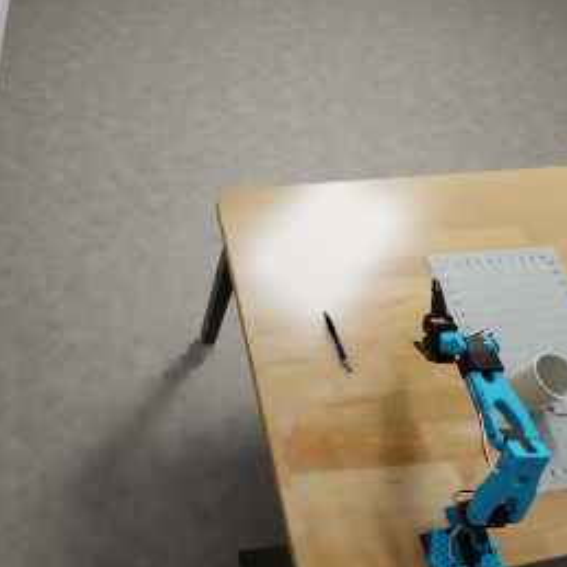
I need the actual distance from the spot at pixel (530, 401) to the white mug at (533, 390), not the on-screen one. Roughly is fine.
approximately 3 cm
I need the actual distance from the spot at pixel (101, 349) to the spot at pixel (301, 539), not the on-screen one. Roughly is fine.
approximately 102 cm
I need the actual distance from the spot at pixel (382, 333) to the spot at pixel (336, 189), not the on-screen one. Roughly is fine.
approximately 35 cm
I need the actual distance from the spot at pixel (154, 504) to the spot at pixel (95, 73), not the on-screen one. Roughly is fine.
approximately 182 cm
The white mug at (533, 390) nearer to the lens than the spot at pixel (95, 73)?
yes
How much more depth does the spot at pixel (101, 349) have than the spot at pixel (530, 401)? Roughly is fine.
approximately 63 cm
